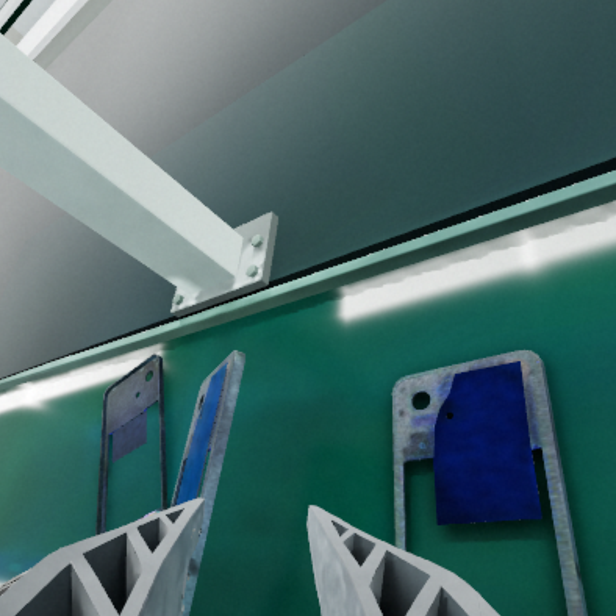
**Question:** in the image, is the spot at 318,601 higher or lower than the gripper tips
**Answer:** lower

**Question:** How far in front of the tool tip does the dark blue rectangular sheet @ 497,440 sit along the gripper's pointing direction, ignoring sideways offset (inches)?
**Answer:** 5.3

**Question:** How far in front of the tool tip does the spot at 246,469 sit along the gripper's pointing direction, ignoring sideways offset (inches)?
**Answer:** 8.9

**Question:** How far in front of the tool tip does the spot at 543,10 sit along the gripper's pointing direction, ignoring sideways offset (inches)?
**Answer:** 10.8

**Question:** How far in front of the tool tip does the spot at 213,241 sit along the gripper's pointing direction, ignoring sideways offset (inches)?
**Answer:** 12.1

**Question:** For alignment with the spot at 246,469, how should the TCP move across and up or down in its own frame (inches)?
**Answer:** left 0.5, then down 3.7

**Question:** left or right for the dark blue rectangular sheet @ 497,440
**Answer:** right

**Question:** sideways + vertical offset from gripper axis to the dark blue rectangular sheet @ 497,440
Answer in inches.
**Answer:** right 4.3, then down 1.4

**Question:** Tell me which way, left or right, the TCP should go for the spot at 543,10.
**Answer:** right

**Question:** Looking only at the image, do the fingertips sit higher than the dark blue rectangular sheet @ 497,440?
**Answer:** no

